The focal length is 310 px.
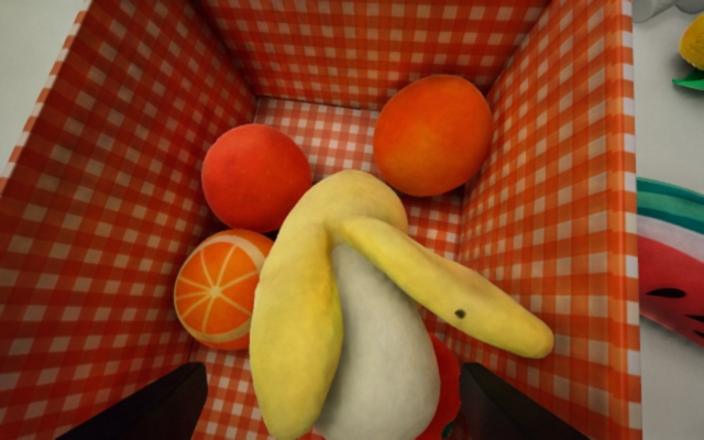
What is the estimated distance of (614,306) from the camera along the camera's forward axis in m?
0.072

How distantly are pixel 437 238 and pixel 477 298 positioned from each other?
0.294ft

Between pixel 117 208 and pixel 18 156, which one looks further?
pixel 117 208

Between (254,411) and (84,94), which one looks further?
(254,411)

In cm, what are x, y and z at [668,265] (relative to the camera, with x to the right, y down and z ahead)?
(12.2, 1.8, 12.0)

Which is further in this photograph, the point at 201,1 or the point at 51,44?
the point at 51,44

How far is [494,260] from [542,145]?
1.79 inches

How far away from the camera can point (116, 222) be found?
0.406 feet

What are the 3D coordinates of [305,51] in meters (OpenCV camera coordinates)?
(-0.023, -0.084, 0.156)

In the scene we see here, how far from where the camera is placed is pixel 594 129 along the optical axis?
8.7 centimetres

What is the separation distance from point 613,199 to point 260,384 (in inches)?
3.82

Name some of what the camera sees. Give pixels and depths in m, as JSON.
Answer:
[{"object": "orange plush", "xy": [448, 111], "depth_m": 0.130}, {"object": "small red plush", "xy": [254, 188], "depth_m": 0.135}, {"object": "banana plush", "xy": [315, 278], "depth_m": 0.082}]

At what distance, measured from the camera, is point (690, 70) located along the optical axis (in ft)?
0.594

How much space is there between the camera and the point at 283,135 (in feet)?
0.484

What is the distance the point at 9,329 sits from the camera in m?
0.098

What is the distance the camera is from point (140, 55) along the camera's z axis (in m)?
0.127

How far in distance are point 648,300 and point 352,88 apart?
0.172 m

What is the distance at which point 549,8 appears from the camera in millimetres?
118
